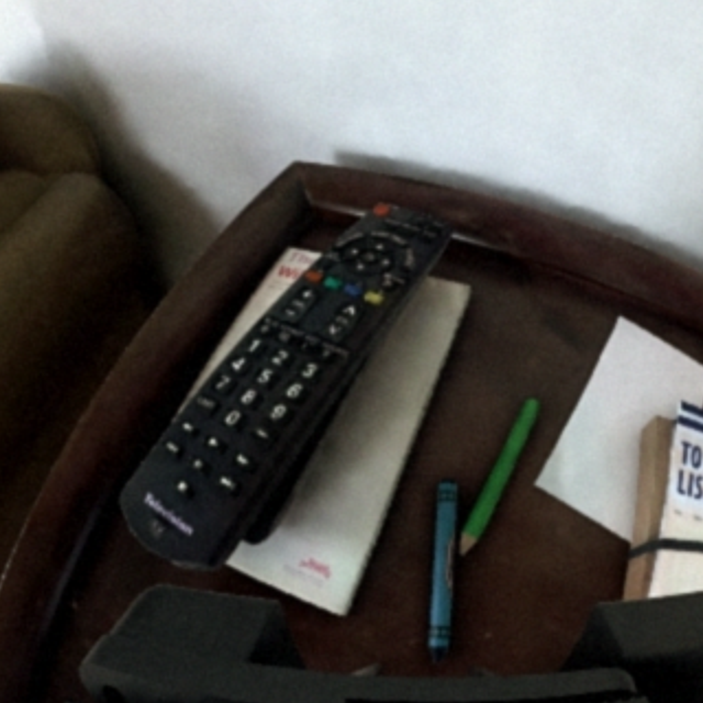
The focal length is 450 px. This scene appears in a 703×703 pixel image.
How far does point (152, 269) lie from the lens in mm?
677

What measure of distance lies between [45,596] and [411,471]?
204mm

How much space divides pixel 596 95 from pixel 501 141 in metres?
0.07

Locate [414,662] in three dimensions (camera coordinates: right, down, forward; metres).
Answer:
(0.023, 0.127, 0.151)

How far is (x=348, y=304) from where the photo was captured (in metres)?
0.20

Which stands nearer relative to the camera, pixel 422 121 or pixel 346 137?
pixel 422 121

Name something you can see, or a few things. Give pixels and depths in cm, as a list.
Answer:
- white paper card (596, 462): 18.9 cm
- black remote control (295, 376): 17.6 cm

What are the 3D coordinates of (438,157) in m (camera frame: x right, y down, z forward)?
(0.060, -0.147, 0.311)

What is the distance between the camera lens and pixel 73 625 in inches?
6.84

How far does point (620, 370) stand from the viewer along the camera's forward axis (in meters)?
0.22

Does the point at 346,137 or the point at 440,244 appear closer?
the point at 440,244

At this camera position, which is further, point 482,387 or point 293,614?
point 482,387

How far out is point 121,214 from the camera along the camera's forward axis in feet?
1.49

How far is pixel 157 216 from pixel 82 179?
0.14 m

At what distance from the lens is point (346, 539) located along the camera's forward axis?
0.18 metres

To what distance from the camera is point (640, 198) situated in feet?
0.81

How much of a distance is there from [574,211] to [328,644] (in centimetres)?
31.1

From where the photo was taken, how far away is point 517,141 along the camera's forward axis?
268 millimetres
